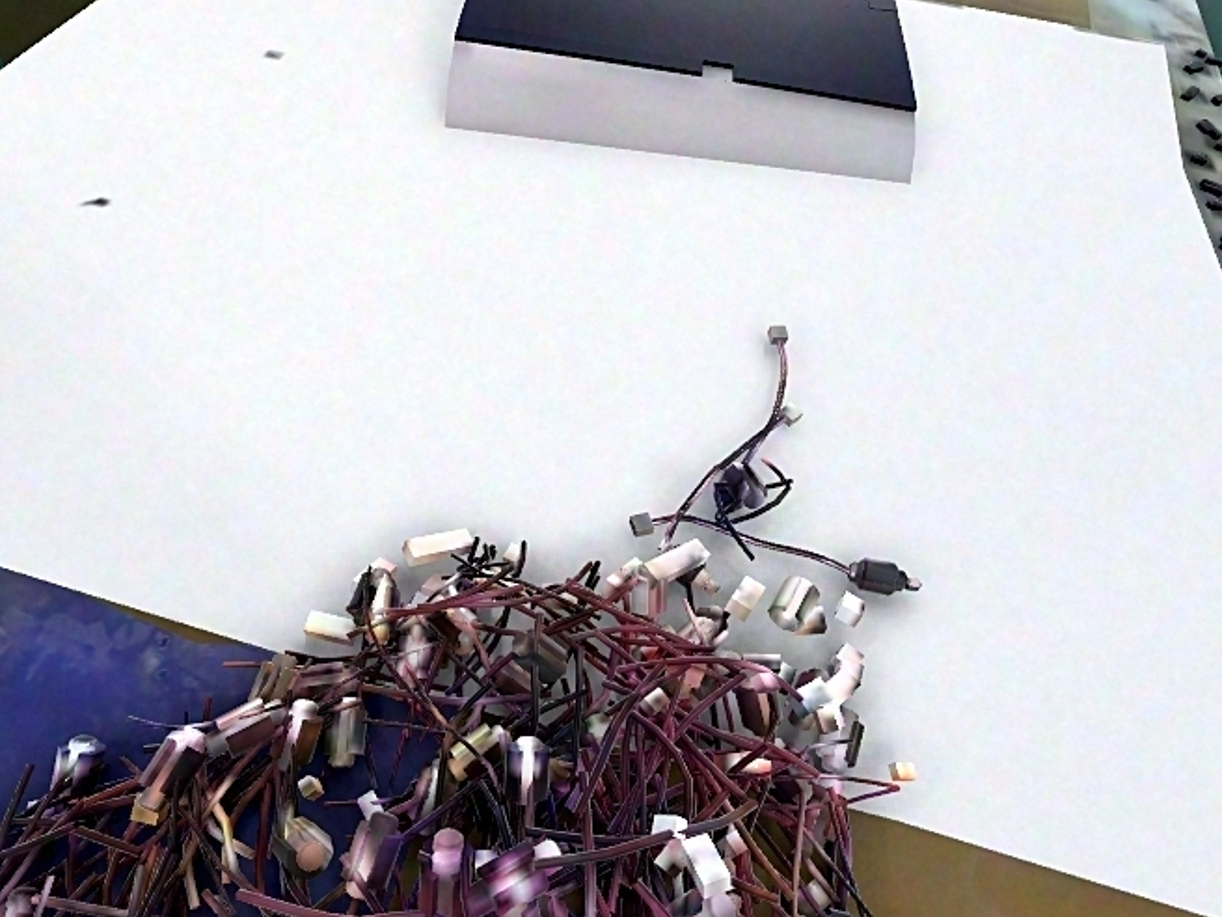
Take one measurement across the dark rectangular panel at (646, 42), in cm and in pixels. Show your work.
Real size ≈ 14.7 cm
Opposite edges: (458, 20), (910, 75)
Size in the image = √((910 - 458)² + (75 - 20)²) = 455 px
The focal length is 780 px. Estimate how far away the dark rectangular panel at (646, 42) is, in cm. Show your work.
Distance from the camera = focal length · real size / size in the image = 780 · 14.7 / 455 = 25.2 cm
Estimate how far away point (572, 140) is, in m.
0.24
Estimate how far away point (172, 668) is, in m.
0.15
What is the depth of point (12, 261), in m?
0.20
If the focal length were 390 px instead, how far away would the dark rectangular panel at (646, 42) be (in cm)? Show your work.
Distance from the camera = focal length · real size / size in the image = 390 · 14.7 / 455 = 12.6 cm
